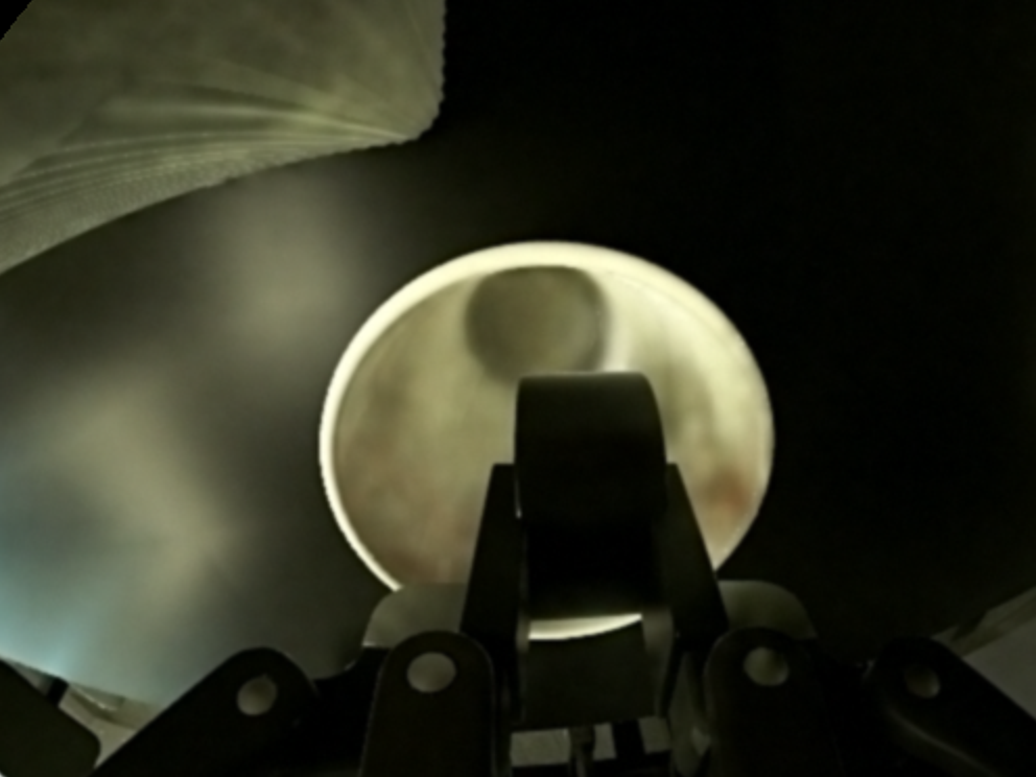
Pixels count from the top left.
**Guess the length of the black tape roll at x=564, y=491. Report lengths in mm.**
around 42 mm

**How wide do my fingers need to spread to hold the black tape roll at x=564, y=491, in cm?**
around 2.2 cm

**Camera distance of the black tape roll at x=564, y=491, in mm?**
around 69 mm

